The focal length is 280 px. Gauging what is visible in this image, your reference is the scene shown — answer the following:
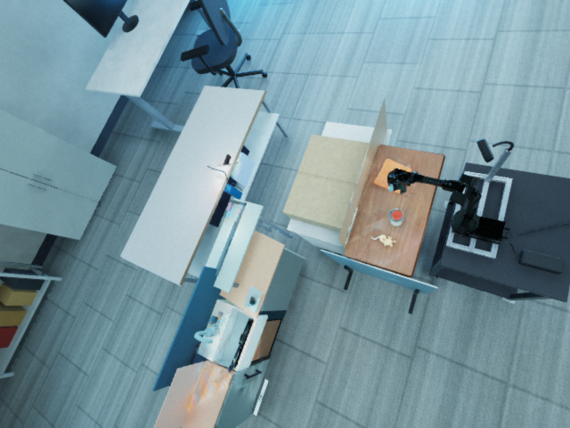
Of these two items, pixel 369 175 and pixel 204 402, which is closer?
pixel 369 175

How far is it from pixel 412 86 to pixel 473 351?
2.01 meters

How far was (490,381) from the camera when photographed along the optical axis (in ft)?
5.13

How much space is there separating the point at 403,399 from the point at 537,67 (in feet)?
8.24

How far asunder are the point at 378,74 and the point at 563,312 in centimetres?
216.6

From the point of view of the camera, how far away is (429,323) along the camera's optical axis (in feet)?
5.78

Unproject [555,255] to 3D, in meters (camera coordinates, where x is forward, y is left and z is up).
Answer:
(1.098, -1.125, -0.171)

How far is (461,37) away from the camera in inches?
88.81

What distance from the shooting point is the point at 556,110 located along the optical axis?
1834mm

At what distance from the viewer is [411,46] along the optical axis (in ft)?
7.89

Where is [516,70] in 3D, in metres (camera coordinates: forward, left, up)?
(2.011, -1.750, 1.075)

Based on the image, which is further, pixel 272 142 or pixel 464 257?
pixel 272 142

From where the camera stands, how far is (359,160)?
1497mm

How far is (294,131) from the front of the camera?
2.61 metres

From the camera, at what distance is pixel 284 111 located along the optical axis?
2.73m

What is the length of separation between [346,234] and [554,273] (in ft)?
2.79

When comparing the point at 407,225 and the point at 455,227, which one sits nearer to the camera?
the point at 455,227
